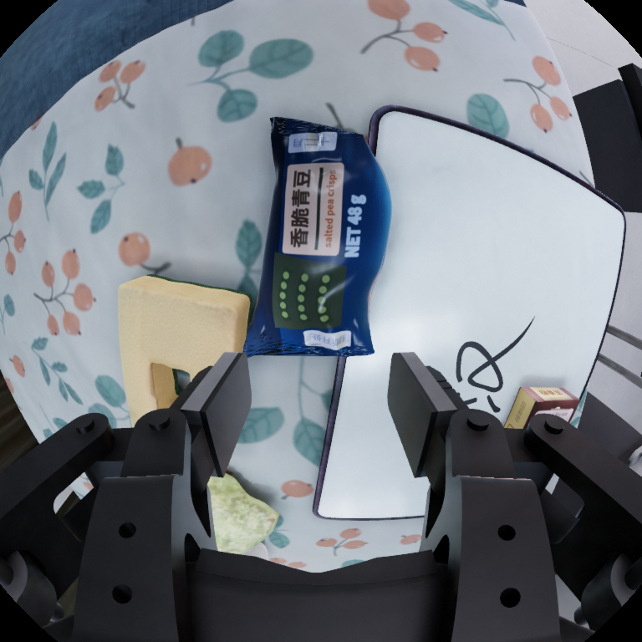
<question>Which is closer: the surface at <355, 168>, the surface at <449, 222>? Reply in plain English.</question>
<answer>That would be the surface at <355, 168>.</answer>
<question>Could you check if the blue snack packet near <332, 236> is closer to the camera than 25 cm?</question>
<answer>yes</answer>
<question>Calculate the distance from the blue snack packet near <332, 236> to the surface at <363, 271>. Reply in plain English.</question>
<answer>Approximately 2 cm.</answer>
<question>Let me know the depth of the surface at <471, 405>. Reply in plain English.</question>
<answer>17 cm, roughly.</answer>
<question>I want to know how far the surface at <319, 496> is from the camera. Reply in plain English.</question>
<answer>Close to 20 cm.</answer>
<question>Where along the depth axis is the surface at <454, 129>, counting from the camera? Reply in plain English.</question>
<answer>Maybe 12 cm.</answer>
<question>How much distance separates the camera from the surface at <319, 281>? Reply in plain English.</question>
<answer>Its depth is about 12 cm.</answer>
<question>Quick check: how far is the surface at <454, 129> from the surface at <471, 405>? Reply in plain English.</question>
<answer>That's roughly 17 cm.</answer>
